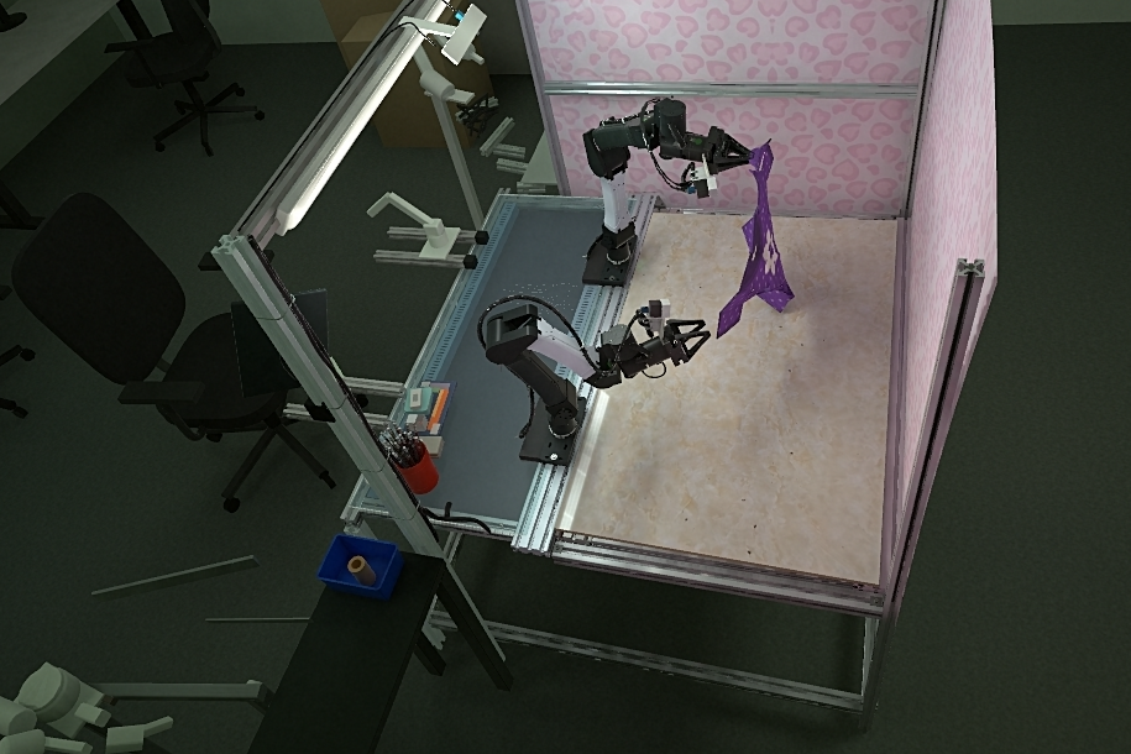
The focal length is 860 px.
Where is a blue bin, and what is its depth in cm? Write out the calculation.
Pixel: (377, 553)
Endpoints: (324, 558), (399, 573)
Apparent size = √((399 - 324)² + (573 - 558)²) = 76 px
Actual size ≈ 17.6 cm
Depth = focal length · actual size / apparent size = 860 · 17.6 / 76 = 199.2 cm
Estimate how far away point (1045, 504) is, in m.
2.60
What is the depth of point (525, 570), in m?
2.77
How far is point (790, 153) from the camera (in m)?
2.47
